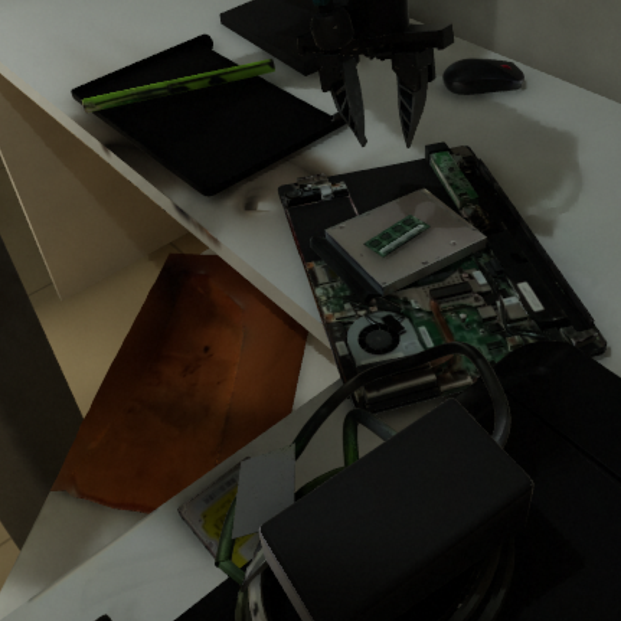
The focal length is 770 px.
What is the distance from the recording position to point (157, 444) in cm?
77.4

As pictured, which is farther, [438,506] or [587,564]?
[587,564]

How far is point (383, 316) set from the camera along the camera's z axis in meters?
0.710

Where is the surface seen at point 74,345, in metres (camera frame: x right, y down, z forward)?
(-0.550, 0.078, 1.826)

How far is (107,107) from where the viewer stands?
3.367 feet

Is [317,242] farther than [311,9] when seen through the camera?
No

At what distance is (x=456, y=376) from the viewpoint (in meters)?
0.659

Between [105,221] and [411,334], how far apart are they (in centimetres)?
135.7

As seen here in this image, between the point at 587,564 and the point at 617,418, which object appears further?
the point at 617,418

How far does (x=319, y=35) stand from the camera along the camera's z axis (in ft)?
1.949

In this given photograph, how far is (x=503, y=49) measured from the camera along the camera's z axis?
1.077 m

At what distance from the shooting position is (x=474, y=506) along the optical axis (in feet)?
1.098

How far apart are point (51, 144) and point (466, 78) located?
1.034m

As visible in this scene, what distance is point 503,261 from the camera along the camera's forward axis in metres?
0.746

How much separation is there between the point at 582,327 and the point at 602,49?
444 mm

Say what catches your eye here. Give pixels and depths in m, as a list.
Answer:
- green memory module [407, 224]: 0.776 m
- green battery pack [189, 81]: 1.041 m
- black computer mouse [464, 79]: 1.000 m
- silver disc drive [420, 258]: 0.745 m

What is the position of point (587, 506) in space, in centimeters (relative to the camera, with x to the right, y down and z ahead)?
(14.0, 9.9, 39.7)

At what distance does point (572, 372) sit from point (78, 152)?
1501 mm
